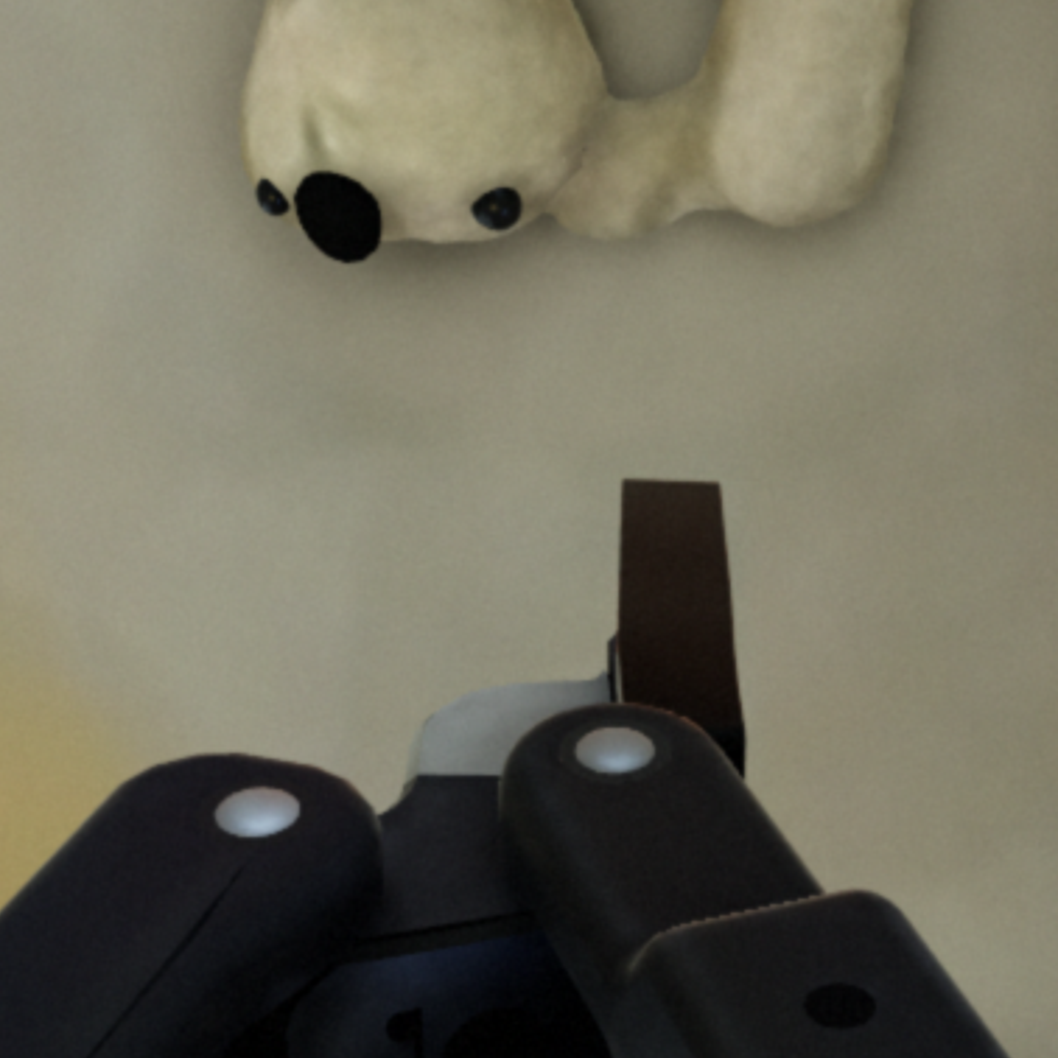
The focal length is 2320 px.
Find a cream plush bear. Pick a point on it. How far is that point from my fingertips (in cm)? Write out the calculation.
Where the fingertips would meet: at (1009, 595), depth ≈ 17.1 cm
Cream plush bear: at (782, 121), depth ≈ 33.8 cm
Ahead = object depth - fingertip depth = 33.8 - 17.1 = 16.7 cm
Right of the fingertips ≈ -1.0 cm
Down from the fingertips ≈ -6.7 cm
Distance = sqrt(ahead^2 + right^2 + down^2) = sqrt(16.7^2 + (-1.0)^2 + (-6.7)^2) = 18.0 cm
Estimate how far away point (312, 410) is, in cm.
37.8
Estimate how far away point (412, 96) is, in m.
0.34
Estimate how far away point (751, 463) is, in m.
0.35
